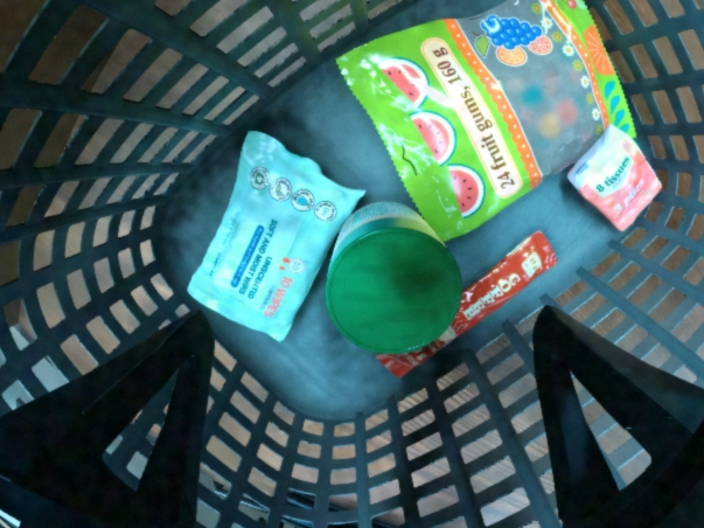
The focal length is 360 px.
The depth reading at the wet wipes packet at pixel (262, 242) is 22.1 cm.
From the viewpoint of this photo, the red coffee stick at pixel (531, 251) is 23.3 cm away.
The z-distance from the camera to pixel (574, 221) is 23.8 cm.
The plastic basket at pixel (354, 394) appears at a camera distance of 29.1 cm.
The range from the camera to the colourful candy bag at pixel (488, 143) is 19.4 cm.
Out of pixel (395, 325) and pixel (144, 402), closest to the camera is pixel (144, 402).
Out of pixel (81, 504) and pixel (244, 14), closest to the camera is pixel (81, 504).
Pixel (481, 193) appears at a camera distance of 20.9 cm.
